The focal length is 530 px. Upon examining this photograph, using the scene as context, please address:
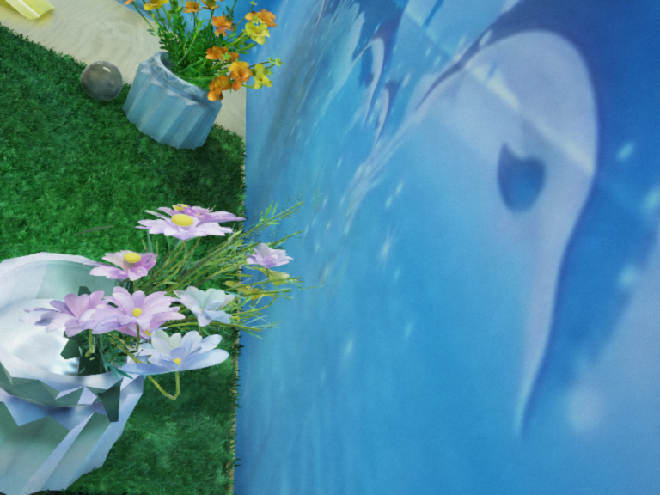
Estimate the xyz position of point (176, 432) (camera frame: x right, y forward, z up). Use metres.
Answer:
(-0.091, 0.316, -0.109)

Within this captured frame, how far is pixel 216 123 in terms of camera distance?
0.675 metres

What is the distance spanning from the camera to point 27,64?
522mm

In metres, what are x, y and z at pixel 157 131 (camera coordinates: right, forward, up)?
(-0.176, 0.546, 0.118)

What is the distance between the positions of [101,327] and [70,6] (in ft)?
2.259

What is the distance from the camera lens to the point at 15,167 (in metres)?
0.406

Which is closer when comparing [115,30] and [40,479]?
[40,479]

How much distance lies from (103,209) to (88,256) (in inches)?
2.22

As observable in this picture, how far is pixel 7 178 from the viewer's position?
1.295ft

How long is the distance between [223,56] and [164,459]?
0.359 m

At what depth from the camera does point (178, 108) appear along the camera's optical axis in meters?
0.533

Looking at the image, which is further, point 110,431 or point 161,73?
point 161,73

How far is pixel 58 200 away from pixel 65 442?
23.0cm

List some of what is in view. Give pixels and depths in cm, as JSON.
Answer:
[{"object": "round grey pebble", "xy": [101, 77], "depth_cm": 52.9}, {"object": "white pot", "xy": [180, 92], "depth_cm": 53.0}]

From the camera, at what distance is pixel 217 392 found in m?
0.353

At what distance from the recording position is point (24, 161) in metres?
0.416

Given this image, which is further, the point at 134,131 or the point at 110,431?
the point at 134,131

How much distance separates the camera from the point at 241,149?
64.8 cm
